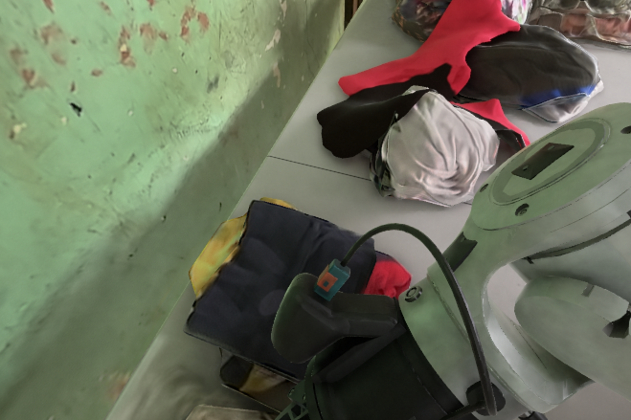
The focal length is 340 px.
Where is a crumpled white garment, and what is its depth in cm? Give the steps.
Pixel: (422, 168)
Edges: (408, 198), (461, 109)
Size in the image = √((461 - 408)² + (198 - 109)²) = 104 px
Actual size ≈ 12.4 cm
Depth = focal length × actual size / size in the image = 340 × 12.4 / 104 = 40.5 cm
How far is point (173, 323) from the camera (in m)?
0.360
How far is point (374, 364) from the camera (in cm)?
16.7
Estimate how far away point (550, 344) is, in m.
0.141
